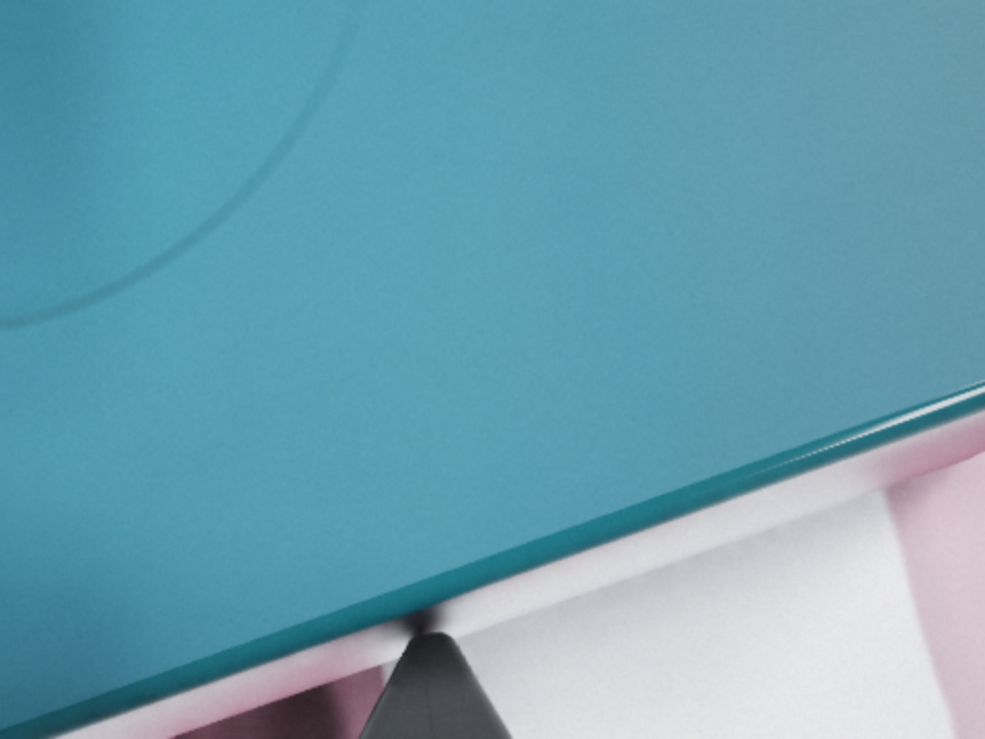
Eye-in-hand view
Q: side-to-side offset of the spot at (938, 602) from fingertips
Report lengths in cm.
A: right 6.8 centimeters
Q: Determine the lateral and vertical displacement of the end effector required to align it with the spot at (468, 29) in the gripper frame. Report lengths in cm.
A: right 0.3 centimeters; up 6.9 centimeters
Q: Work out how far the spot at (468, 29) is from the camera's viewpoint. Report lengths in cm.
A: 9.0 centimeters
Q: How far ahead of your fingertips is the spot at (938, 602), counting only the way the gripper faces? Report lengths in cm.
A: 2.1 centimeters
